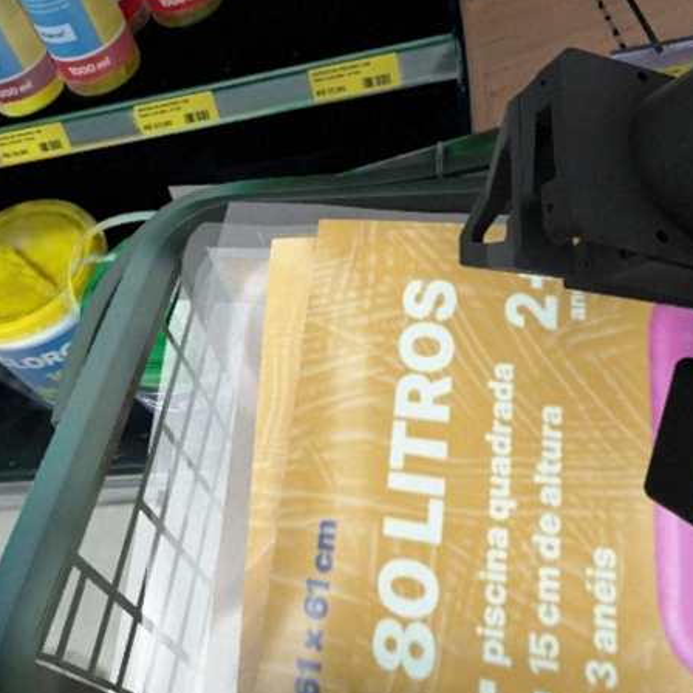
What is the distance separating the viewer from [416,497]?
1.212 ft

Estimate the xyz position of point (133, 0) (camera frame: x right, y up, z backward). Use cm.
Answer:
(-21.0, 34.5, -68.5)

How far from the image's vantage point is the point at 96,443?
36.6cm

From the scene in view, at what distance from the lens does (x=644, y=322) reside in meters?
0.37

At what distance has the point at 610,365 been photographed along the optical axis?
37.0cm

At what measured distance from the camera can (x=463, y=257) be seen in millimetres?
330

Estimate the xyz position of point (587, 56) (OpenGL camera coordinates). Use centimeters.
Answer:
(7.7, 9.6, -24.9)

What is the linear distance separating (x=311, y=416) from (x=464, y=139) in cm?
18.8

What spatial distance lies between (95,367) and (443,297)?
18.0cm

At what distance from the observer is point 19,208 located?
117.0 centimetres

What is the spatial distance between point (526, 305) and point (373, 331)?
74 mm

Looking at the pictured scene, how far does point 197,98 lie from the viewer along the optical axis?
650mm

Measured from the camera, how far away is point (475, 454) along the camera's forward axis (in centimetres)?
36.9

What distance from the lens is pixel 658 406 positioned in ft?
1.19

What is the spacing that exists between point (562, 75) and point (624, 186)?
40 mm

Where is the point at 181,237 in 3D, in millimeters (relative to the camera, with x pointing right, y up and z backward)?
(-102, 68, -451)
